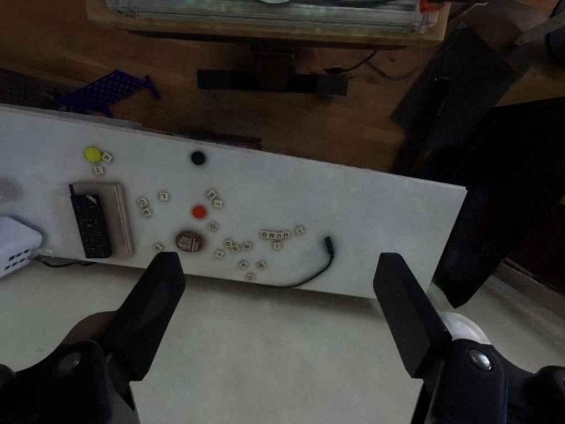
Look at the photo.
Is it the surface at (265,73) or the brown kalimba at (184,244) that's farther from the camera? Answer in a sentence.
The surface at (265,73) is deeper.
What distance is the blue perforated panel at (62,102) from the camera at? Tell me briefly.
Roughly 0.851 m from the viewpoint.
From the camera's point of view, how much farther is the surface at (323,142) than the surface at (475,244)? Tell me briefly.
Estimated 0.320 m.
Order the black remote control at (90,233) and the surface at (265,413) by distance to the camera: which is closest? Answer in a sentence.
The surface at (265,413) is closest.
Find the distance between the beige book at (116,219) and the surface at (8,128). Tell me briefly.
approx 0.305 m
